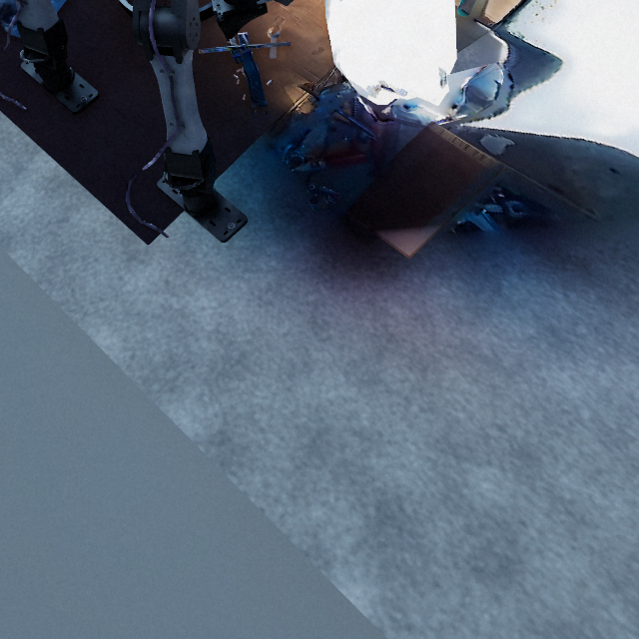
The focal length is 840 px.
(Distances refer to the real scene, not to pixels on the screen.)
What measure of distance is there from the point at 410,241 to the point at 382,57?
0.392 m

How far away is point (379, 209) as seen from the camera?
1.572 m

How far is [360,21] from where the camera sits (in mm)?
1700

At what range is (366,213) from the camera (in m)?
1.571

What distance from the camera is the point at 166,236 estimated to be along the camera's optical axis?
1610 millimetres

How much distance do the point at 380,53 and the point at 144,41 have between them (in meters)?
0.516

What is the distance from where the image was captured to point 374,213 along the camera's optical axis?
5.149 ft

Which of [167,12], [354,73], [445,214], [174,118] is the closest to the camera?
[167,12]

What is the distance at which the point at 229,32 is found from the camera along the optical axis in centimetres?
168.1

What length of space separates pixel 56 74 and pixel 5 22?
258mm

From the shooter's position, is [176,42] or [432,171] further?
[432,171]

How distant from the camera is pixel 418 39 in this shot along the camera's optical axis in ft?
5.334

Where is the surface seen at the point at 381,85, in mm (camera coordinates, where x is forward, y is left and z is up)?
(1640, -122, 458)

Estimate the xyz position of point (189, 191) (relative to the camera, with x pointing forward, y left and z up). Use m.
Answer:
(1.558, 0.242, 0.238)

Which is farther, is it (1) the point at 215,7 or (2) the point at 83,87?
(2) the point at 83,87

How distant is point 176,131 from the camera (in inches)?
57.07

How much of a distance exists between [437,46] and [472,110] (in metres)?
0.139
